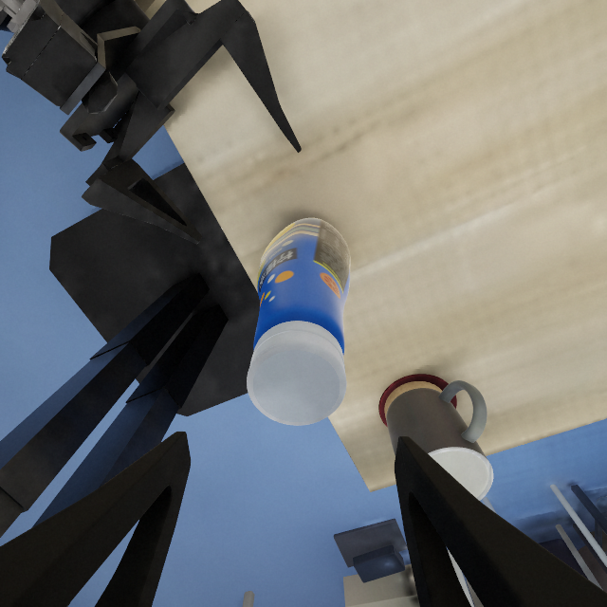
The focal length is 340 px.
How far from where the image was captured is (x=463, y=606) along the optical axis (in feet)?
0.252

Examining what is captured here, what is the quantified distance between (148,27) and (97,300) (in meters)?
0.852

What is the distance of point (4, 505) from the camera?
29.9 cm

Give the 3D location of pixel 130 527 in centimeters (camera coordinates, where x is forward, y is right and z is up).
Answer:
(7.3, -3.7, -4.9)

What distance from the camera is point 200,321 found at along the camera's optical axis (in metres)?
0.808

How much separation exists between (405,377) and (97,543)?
1.183 ft

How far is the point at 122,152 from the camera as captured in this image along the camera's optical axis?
24.3 cm

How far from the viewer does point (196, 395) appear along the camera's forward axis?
99.1 centimetres

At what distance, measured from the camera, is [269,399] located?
138mm

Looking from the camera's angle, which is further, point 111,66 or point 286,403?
point 111,66

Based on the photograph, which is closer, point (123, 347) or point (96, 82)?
point (96, 82)

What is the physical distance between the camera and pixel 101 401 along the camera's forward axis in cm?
43.2

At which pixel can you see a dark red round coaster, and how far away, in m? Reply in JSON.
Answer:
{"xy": [383, 397], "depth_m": 0.396}

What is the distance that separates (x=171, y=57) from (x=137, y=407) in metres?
0.497

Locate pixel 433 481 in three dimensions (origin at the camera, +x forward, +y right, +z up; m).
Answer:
(0.077, 0.030, -0.041)

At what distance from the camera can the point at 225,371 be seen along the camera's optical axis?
0.956 meters

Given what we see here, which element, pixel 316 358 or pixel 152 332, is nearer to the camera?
pixel 316 358

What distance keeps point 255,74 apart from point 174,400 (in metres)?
0.510
